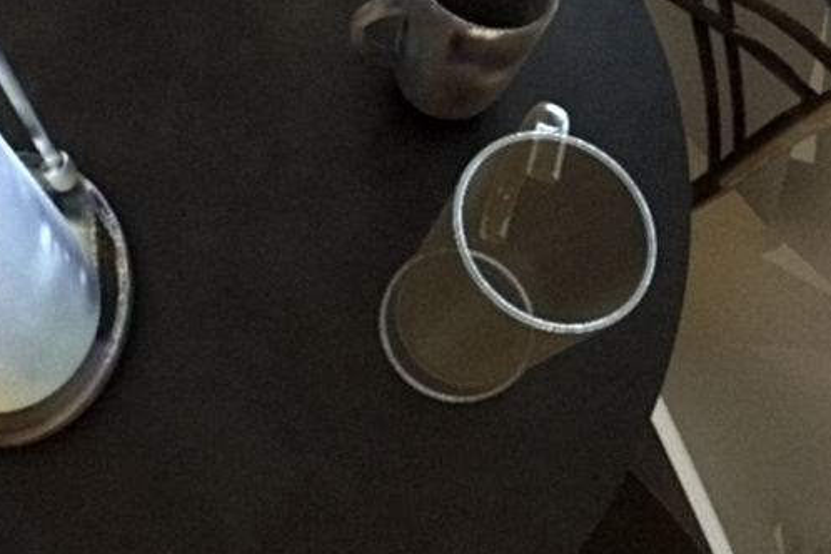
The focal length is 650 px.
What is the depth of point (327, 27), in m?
0.455
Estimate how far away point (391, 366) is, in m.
0.363
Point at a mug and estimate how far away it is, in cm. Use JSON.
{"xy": [496, 7], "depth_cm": 42.8}
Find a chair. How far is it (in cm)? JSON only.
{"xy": [773, 141], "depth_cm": 56.4}
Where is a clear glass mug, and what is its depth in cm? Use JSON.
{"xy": [524, 226], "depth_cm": 33.9}
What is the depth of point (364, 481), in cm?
33.1
